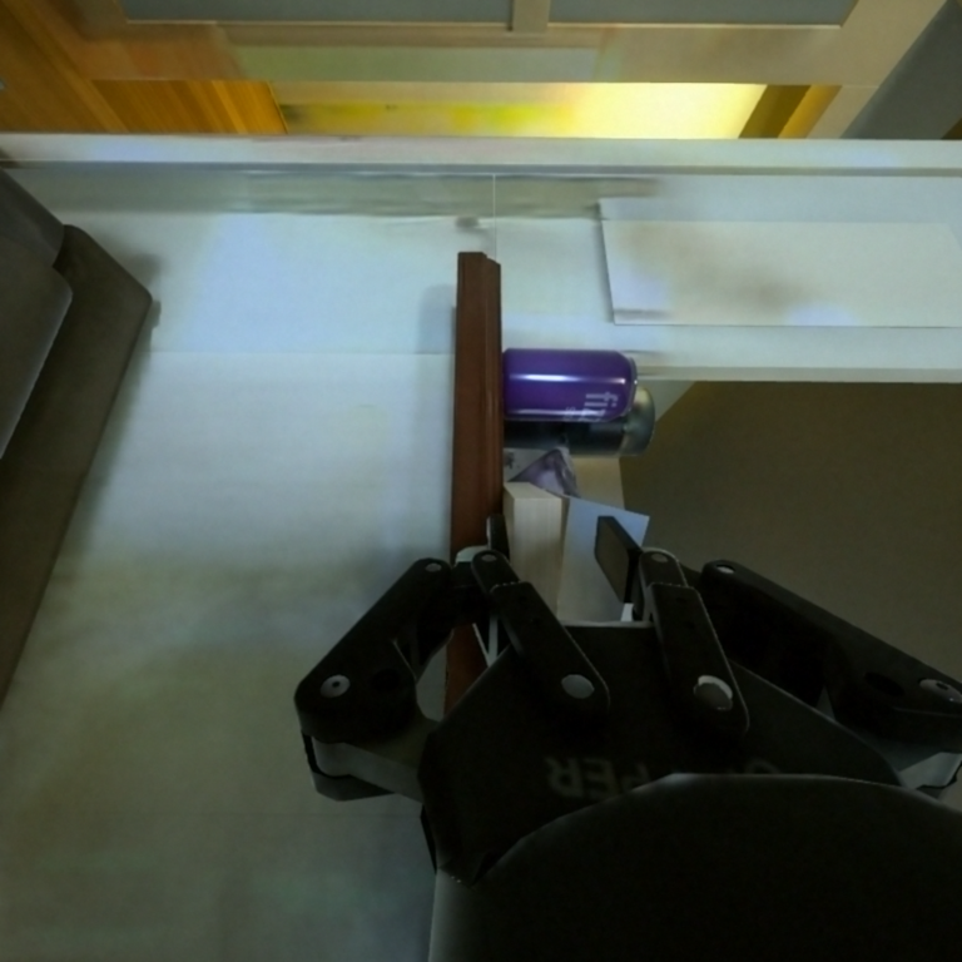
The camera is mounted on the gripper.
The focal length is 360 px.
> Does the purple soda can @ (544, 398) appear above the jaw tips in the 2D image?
yes
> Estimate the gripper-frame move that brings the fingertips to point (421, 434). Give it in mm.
92 millimetres to the left, then 11 millimetres up, then 190 millimetres forward
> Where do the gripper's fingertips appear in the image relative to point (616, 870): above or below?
above
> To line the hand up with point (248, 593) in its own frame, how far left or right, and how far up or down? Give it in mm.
229 millimetres to the left, then 108 millimetres down
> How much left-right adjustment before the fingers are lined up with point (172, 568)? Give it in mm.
298 millimetres to the left
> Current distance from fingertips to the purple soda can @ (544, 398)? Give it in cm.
around 17.7 centimetres
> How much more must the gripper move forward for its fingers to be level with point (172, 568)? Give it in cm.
around 11.3 centimetres
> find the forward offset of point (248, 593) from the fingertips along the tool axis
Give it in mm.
around 102 millimetres
